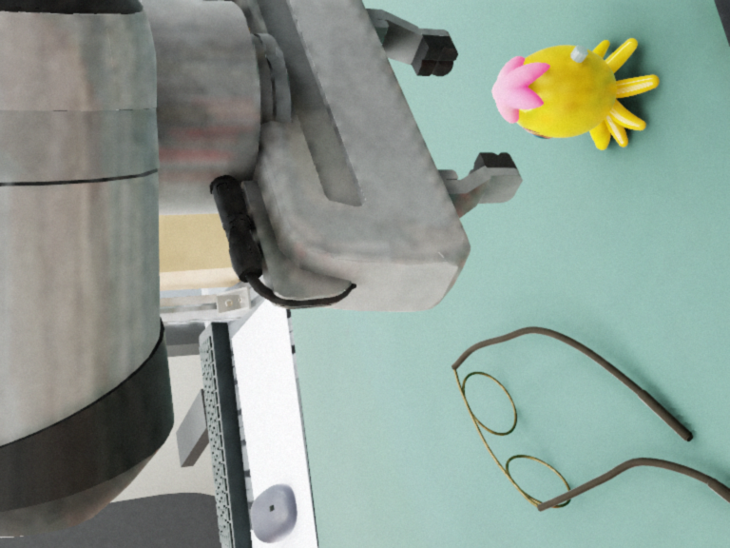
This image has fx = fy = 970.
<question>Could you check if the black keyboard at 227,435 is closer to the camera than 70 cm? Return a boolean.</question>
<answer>False</answer>
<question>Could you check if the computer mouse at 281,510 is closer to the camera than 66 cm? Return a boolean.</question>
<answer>False</answer>
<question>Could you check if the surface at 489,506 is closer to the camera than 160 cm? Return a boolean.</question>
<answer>True</answer>
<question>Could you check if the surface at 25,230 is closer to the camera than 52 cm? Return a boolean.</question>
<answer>True</answer>
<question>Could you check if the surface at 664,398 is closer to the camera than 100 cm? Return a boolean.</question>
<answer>True</answer>
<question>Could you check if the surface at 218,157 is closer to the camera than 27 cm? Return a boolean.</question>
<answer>False</answer>
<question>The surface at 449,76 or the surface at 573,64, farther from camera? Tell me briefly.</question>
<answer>The surface at 449,76 is the more distant one.</answer>
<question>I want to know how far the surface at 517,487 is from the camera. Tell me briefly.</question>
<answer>56.9 cm, roughly.</answer>
